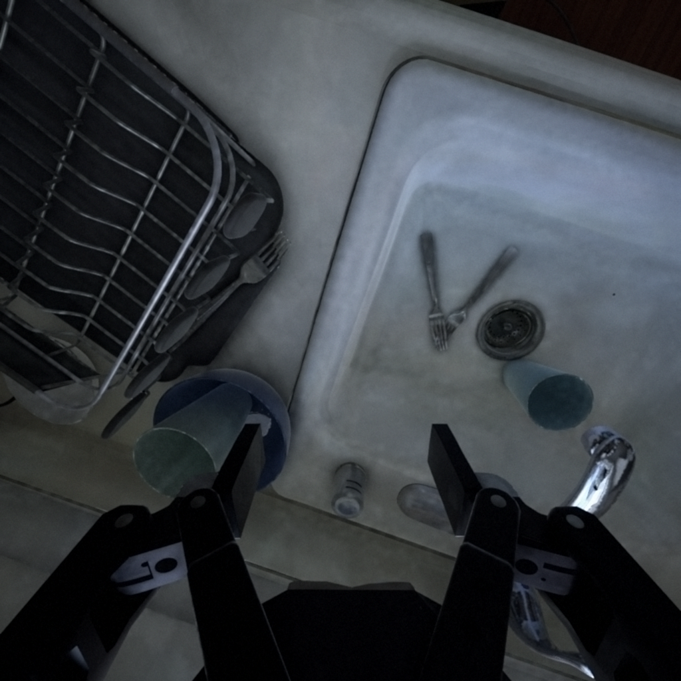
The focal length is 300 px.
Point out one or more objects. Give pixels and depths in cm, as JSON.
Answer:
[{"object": "fork", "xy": [436, 313], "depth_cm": 53.1}, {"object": "sink drain strainer", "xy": [507, 332], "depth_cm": 55.7}, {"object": "dish rack", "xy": [25, 347], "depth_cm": 33.3}, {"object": "light blue cup", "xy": [556, 399], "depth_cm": 48.7}, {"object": "faucet spout", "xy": [608, 444], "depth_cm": 20.9}]

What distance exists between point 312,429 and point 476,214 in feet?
1.356

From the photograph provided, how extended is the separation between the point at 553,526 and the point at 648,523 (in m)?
0.565

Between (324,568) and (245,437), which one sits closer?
(245,437)

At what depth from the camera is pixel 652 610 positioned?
0.208ft

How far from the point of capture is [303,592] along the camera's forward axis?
0.069 m

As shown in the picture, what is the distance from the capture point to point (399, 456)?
421mm

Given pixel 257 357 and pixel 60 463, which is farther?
pixel 60 463

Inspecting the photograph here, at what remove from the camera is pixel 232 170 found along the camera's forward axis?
0.247m

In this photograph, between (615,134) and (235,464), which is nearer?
(235,464)

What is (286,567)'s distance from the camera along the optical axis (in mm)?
401

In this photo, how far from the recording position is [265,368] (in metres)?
0.399

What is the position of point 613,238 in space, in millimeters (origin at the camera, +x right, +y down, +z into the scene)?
(397, -148, 434)

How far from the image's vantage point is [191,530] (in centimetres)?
8.0

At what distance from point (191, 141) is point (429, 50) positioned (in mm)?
245

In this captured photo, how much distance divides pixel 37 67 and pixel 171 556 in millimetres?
471

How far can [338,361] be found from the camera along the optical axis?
1.225 feet

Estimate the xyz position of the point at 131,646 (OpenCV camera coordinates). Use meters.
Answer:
(-0.203, 0.296, 0.289)
